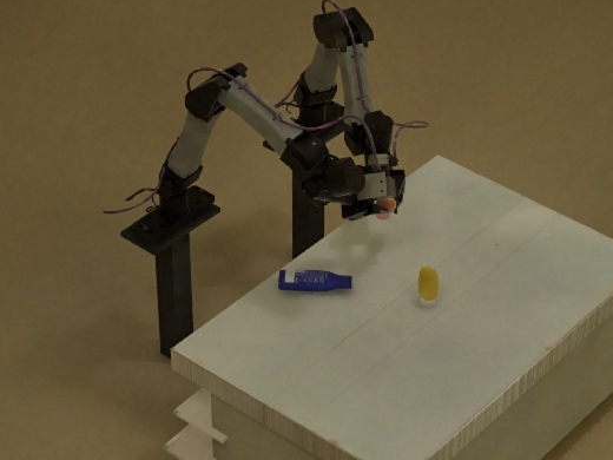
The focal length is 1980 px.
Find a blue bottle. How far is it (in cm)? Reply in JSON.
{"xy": [291, 278], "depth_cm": 419.8}
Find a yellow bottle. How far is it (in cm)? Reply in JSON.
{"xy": [423, 289], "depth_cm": 415.4}
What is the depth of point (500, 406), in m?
3.99
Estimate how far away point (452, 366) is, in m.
4.03
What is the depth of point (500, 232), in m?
4.39
